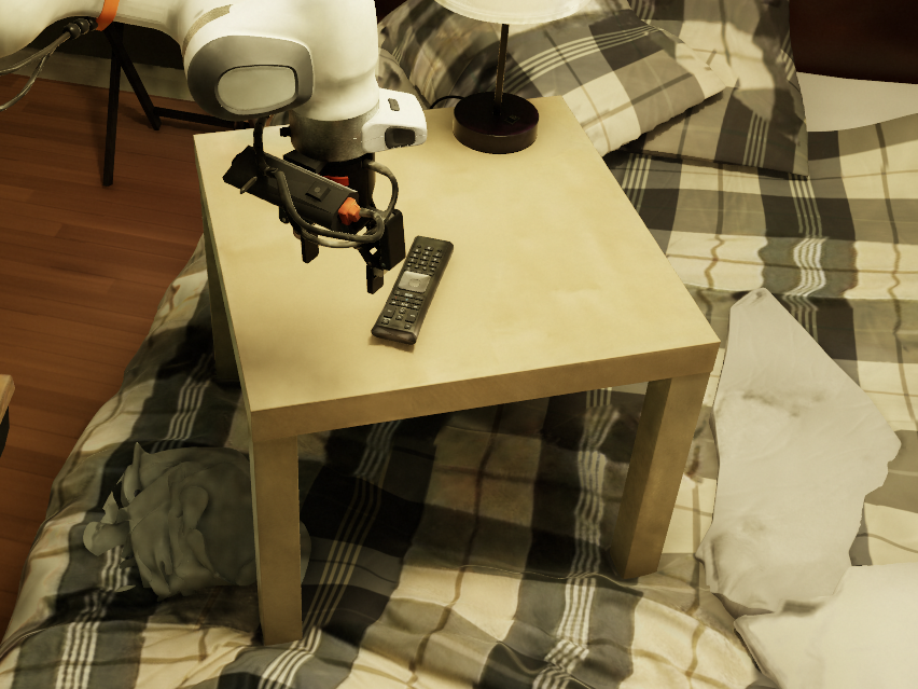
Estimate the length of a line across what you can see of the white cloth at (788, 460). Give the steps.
True size ≈ 24.5 cm
Edge pixels: (715, 447), (885, 479)
Size in the image = sqrt((885 - 715)^2 + (479 - 447)^2) = 173 px
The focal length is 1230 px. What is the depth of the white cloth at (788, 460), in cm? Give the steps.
Distance = focal length * true size / size in the image = 1230 * 24.5 / 173 = 174.2 cm
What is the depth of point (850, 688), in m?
1.472
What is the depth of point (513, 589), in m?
1.626
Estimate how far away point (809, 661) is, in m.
1.511
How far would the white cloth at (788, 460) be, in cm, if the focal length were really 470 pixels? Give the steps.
Distance = focal length * true size / size in the image = 470 * 24.5 / 173 = 66.6 cm
